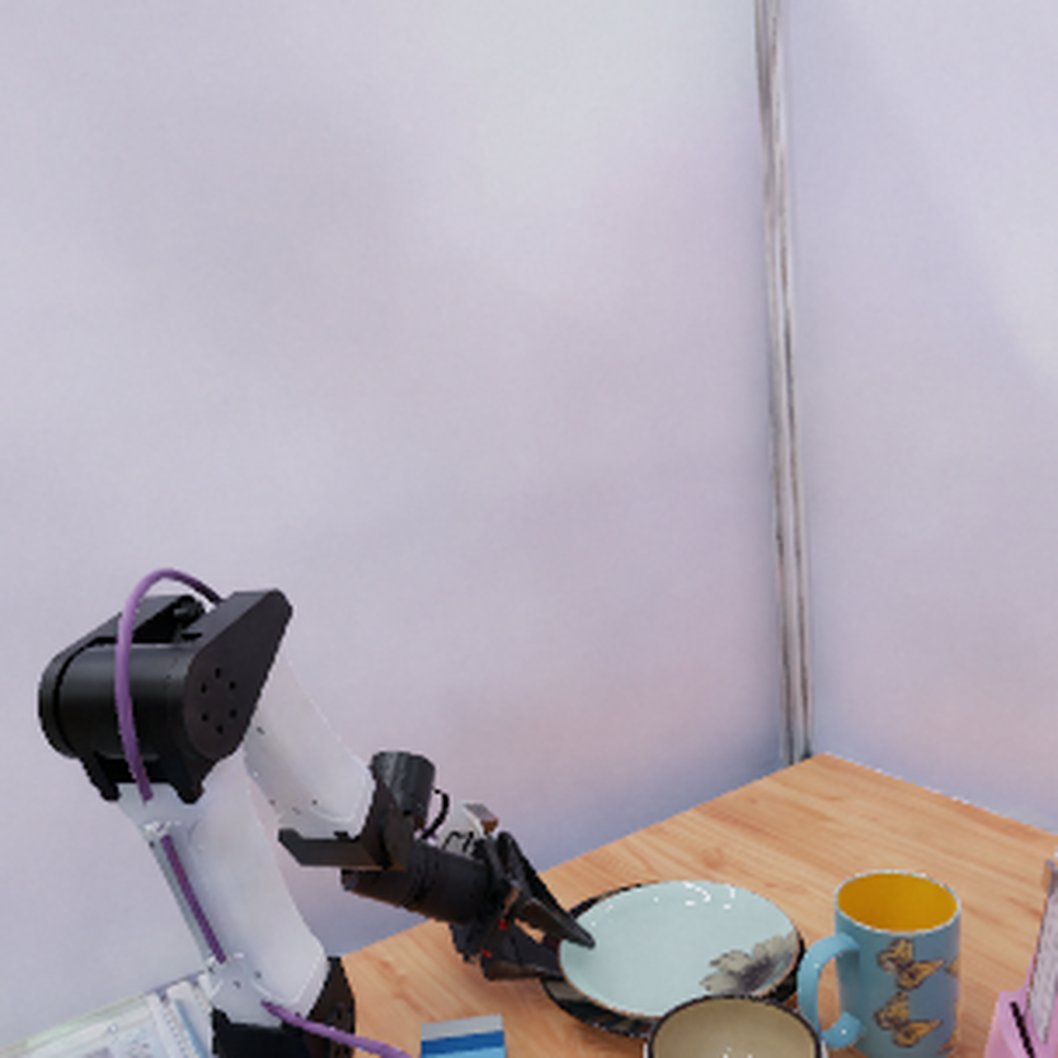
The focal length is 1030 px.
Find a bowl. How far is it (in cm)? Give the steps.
Pixel: (736, 1049)
Opposite edges: (648, 1052), (821, 1052)
Size in the image = 821 − 648 = 173 px
Physical size ≈ 11.3 cm
Distance from the camera = focal length × physical size ÷ size in the image = 1030 × 11.3 ÷ 173 = 67.3 cm
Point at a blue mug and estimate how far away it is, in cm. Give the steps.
Pixel: (910, 941)
Opposite edges: (801, 969), (960, 969)
Size in the image = 960 − 801 = 159 px
Physical size ≈ 11.1 cm
Distance from the camera = focal length × physical size ÷ size in the image = 1030 × 11.1 ÷ 159 = 71.9 cm
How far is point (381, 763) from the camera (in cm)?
85.1
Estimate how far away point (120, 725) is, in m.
0.51
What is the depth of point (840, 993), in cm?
75.4
